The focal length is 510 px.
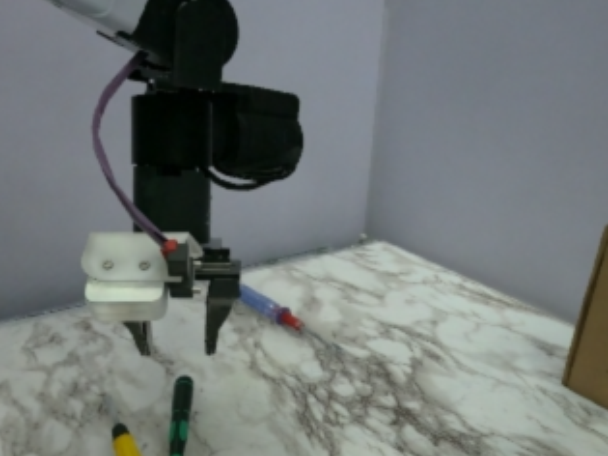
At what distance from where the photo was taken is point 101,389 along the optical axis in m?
0.489

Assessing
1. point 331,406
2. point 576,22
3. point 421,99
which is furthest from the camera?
point 421,99

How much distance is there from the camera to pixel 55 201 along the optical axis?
642 mm

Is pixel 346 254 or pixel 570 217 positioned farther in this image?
pixel 346 254

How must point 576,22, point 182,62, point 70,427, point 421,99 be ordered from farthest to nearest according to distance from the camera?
point 421,99 > point 576,22 > point 70,427 > point 182,62

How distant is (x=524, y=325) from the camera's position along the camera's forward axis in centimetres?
65.7

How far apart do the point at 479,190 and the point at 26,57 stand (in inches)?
24.59

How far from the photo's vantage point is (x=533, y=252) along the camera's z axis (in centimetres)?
70.8

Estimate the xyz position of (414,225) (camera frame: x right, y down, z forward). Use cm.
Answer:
(19.3, -0.5, 88.6)

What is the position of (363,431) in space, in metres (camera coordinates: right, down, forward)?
(0.054, 0.183, 0.453)

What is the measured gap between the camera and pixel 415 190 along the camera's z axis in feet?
2.863

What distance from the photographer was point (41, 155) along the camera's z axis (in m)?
0.621

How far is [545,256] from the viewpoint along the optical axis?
69.5 cm

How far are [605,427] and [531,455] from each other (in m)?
0.097

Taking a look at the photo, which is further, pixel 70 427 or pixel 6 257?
pixel 6 257

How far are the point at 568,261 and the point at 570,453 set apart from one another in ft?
0.982

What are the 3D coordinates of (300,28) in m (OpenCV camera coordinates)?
(-0.005, -0.309, 0.790)

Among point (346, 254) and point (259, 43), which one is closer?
point (259, 43)

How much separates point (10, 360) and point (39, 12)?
38.2 cm

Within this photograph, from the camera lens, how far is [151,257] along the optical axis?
29.2 cm

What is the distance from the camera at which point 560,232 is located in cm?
67.3

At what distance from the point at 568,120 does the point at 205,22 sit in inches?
20.24

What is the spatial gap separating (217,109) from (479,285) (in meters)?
0.535
